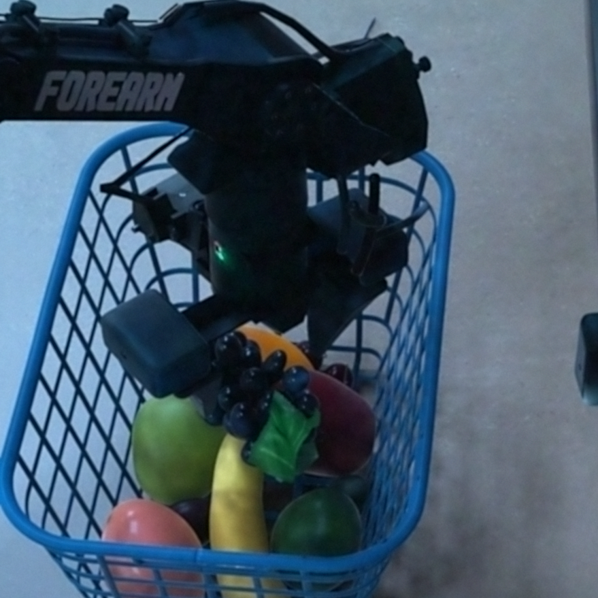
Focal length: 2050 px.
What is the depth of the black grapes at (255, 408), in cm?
132.5
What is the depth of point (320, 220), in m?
1.23
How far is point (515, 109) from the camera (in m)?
1.62
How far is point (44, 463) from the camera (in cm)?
137.8
